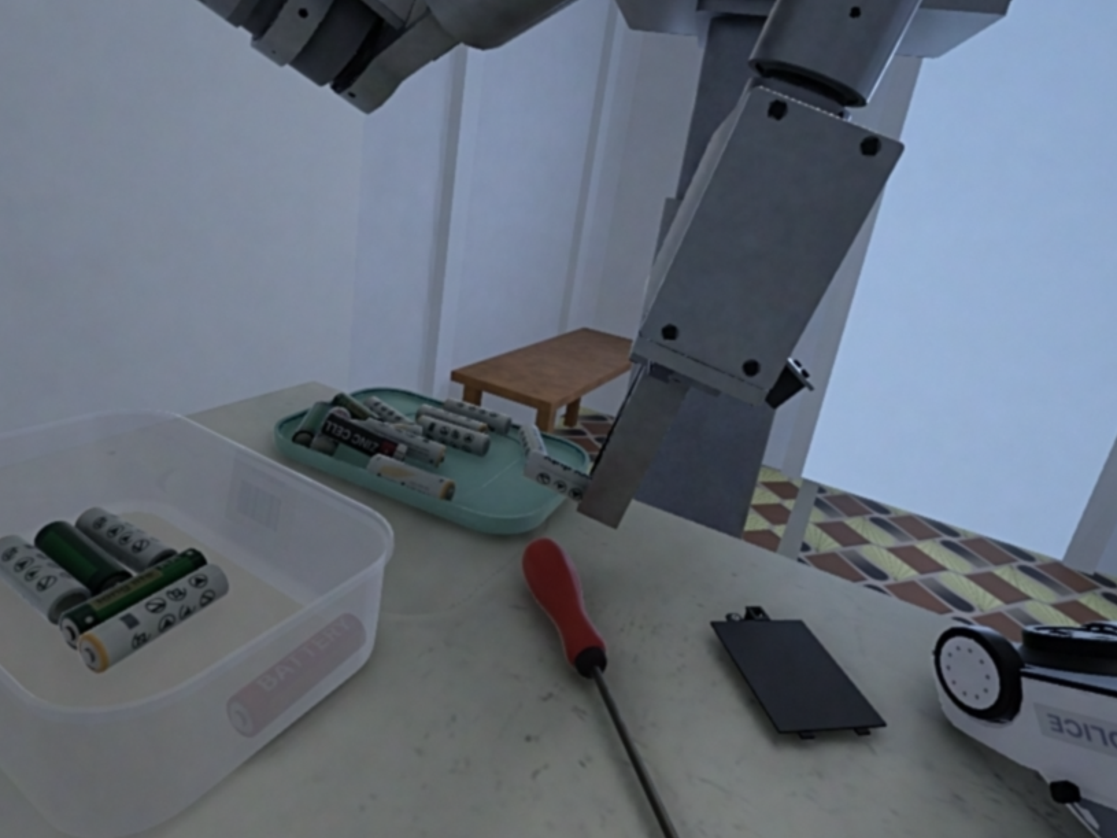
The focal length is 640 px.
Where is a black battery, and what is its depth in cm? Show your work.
Location: (377, 442)
Edge pixels: (323, 421), (404, 459)
Span in the image = sqrt((404 - 323)**2 + (459 - 421)**2) = 89 px
Actual span ~ 5.0 cm
Depth = focal length * actual span / span in the image = 640 * 5.0 / 89 = 36.0 cm
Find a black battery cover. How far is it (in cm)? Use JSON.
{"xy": [810, 689], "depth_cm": 24.4}
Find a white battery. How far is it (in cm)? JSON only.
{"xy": [104, 652], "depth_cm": 20.6}
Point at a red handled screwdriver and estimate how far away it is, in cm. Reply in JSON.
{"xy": [550, 571], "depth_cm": 27.1}
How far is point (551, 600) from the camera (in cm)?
26.1
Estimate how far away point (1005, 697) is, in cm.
21.8
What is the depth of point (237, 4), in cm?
35.0
